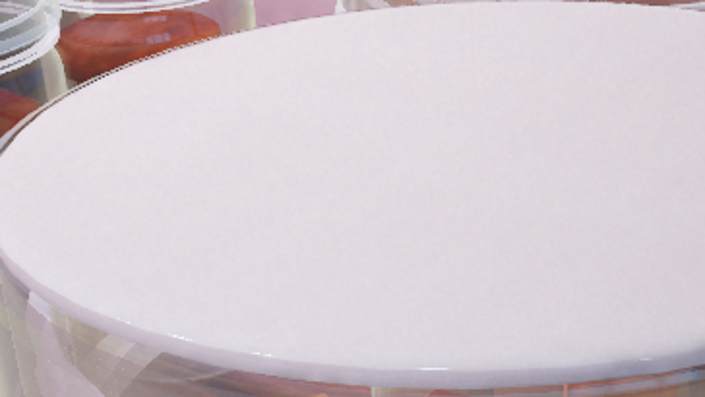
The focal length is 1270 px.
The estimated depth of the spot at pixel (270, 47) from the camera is 8.6 cm.
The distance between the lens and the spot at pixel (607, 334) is 4.7 cm.
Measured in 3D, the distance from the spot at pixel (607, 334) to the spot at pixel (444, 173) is 1.9 cm.
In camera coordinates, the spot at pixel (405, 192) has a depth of 6.2 cm.
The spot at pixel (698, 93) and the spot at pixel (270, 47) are 2.9 cm apart.
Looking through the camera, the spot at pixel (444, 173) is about 6.4 cm away.
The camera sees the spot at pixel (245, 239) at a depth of 5.8 cm.
